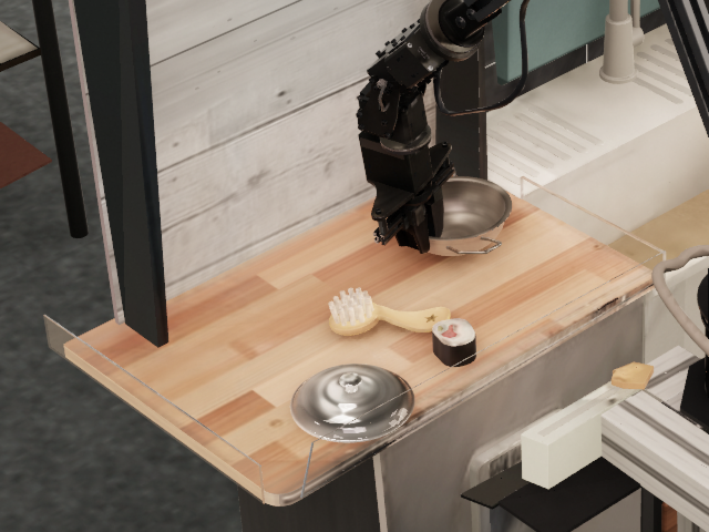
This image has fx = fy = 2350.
- What's the z-distance of the yellow brush seen at column 350, row 316 from the camera?
1: 9 ft 2: 6 ft 3: 14 ft 4: 21 ft
- 2
- distance camera pixel column 355, row 365
1: 11 ft 2: 41 ft 3: 6 ft 4: 21 ft
- 3
- Based on this photo, what's the distance between the yellow brush seen at column 350, row 316 and pixel column 694, row 529 in feet?
- 1 ft.
